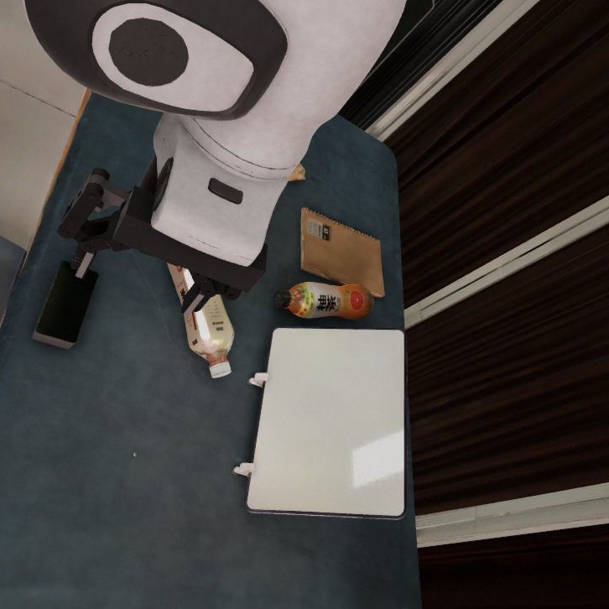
Work out how much farther the orange drink bottle at pixel x=325, y=300 lies from the camera than the rectangular block at pixel x=62, y=298 does. Use inches.
9.1 in

Distance between the brown spiral notebook at pixel x=344, y=245 and the white board at pixel x=361, y=467 please
Use inches.
20.2 in

For this image, determine the depth of the spot at x=85, y=211. Use inches.
15.9 in

Based on this photo, what's the distance between the orange drink bottle at pixel x=325, y=300 and the rectangular block at pixel x=62, y=298, in inches?
16.6 in

Relative to the camera, is the brown spiral notebook at pixel x=344, y=245 farther off than the white board at pixel x=361, y=467? (yes/no)
yes

Estimate the distance that separates the spot at x=60, y=33 and the spot at x=101, y=179. Use inches.
6.7 in

how far past the spot at x=60, y=33 is the spot at x=101, y=179, depth-wise
Use inches.
6.4 in

